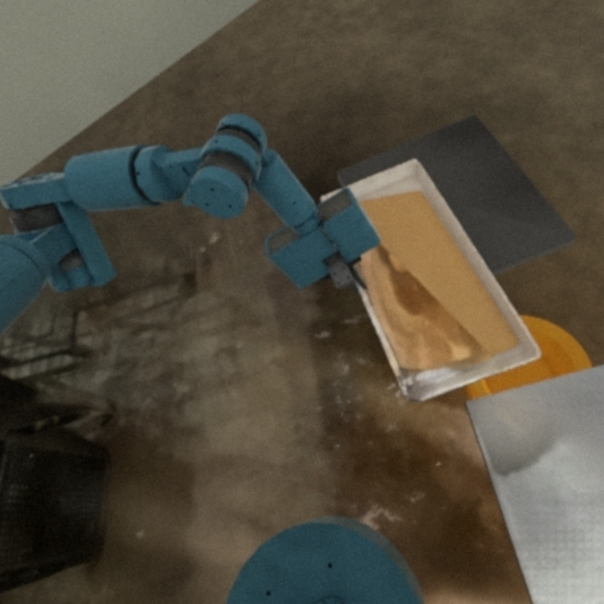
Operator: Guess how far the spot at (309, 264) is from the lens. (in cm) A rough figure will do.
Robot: 55cm.
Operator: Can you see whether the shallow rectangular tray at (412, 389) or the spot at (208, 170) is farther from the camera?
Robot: My answer is the shallow rectangular tray at (412, 389).
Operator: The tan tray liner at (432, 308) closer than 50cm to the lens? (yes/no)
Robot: No
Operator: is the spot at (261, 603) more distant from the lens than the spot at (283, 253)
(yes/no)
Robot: Yes
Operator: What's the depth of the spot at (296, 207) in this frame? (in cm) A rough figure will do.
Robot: About 48cm.
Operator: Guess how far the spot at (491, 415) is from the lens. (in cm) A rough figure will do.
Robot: The depth is 56cm.
